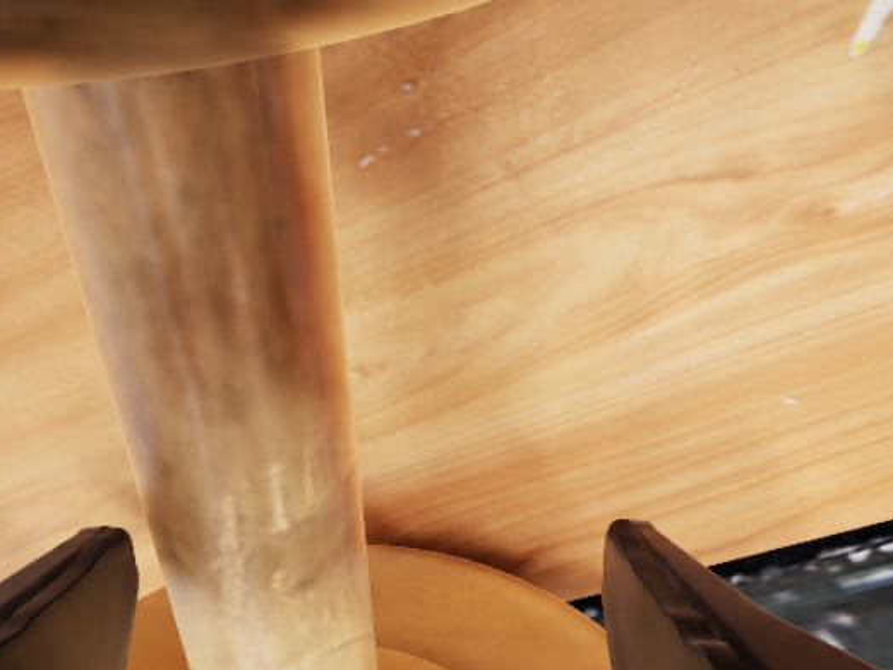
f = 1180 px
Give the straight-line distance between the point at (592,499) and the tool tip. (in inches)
4.3

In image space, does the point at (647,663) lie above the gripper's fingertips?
no

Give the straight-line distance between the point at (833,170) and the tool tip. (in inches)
3.6

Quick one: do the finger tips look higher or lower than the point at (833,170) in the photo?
lower

